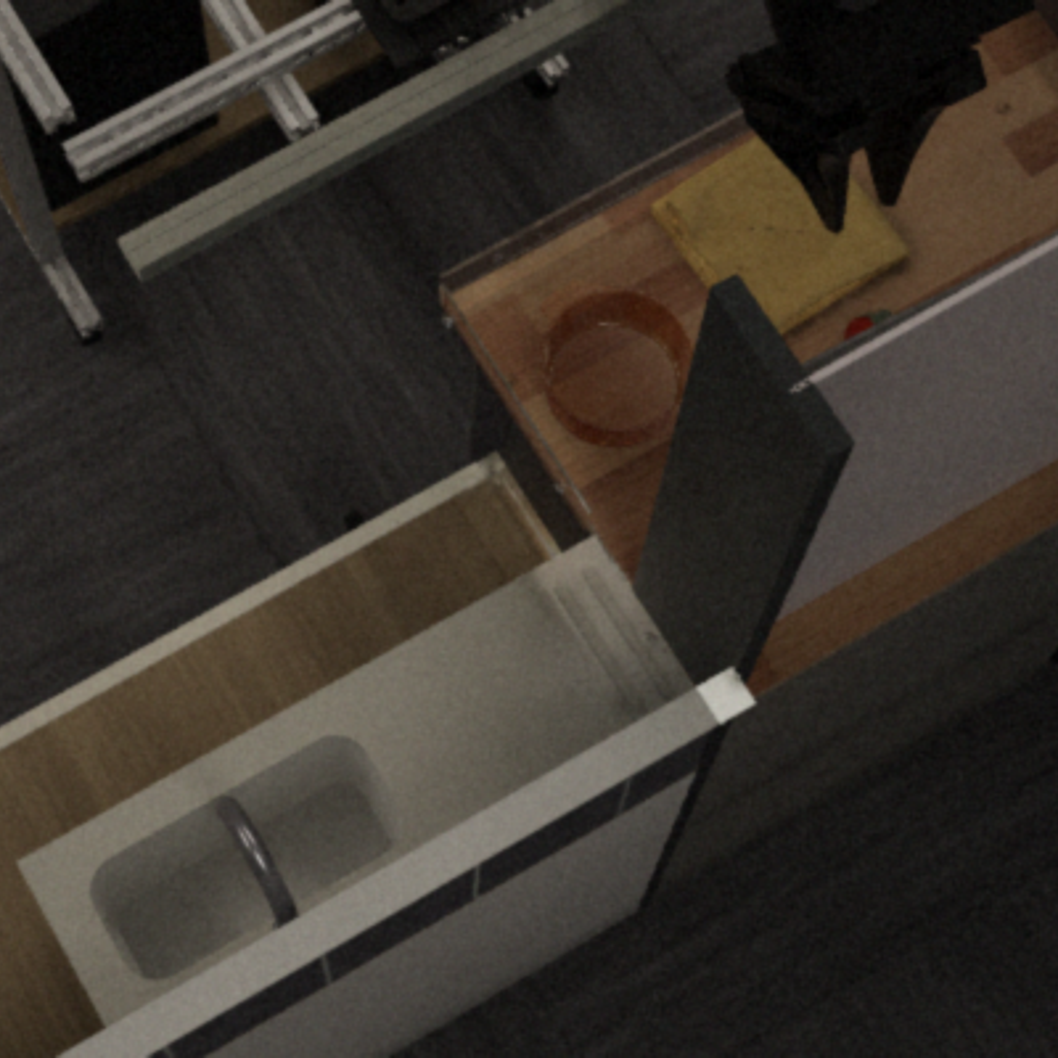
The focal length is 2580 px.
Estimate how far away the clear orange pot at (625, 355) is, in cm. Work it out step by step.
Actual size ≈ 9.0 cm
Edges: (617, 288), (617, 447)
Apparent size = 447 - 288 = 159 px
Distance = focal length · actual size / apparent size = 2580 · 9.0 / 159 = 146.0 cm
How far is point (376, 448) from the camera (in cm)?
210.5
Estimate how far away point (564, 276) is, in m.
1.50
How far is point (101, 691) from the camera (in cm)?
155.1
